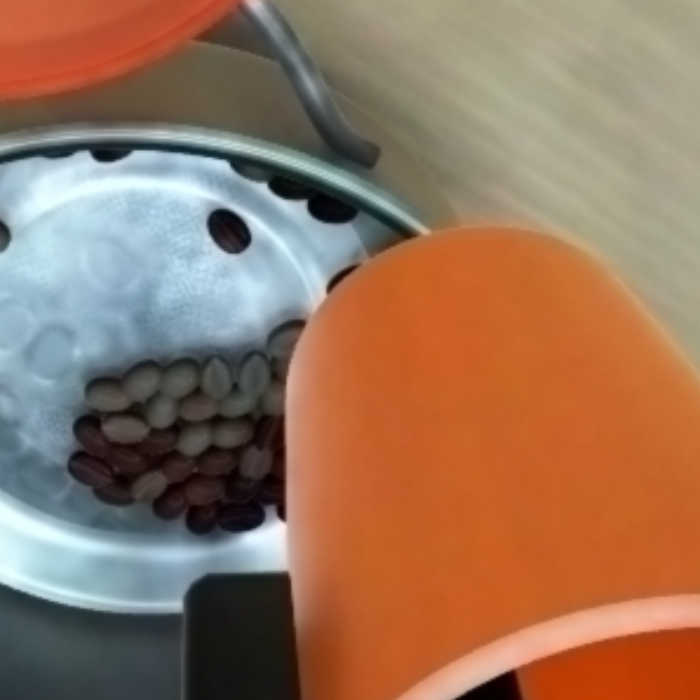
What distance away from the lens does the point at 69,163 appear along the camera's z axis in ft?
0.783

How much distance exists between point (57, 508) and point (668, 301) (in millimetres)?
112

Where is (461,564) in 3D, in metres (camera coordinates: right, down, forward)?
(0.006, 0.012, 0.085)

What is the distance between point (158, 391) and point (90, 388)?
1.1 cm

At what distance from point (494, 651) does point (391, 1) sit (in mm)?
168

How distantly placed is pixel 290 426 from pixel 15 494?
0.527 feet

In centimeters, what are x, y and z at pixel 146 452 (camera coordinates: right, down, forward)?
(-3.5, 1.8, 26.2)

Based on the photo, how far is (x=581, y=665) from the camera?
124mm

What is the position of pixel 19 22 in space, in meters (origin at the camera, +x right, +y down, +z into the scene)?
(-0.035, -0.035, 0.157)

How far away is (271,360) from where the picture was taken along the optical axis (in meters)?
0.256

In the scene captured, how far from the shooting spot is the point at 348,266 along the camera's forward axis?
25.0cm

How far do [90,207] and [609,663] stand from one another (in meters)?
0.142

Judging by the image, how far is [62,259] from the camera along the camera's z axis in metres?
0.246

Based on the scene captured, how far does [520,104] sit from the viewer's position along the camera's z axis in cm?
24.2

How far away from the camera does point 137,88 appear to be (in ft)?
0.653

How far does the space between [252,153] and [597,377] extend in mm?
89

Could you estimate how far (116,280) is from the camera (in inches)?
9.81

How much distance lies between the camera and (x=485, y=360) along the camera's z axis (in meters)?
0.103
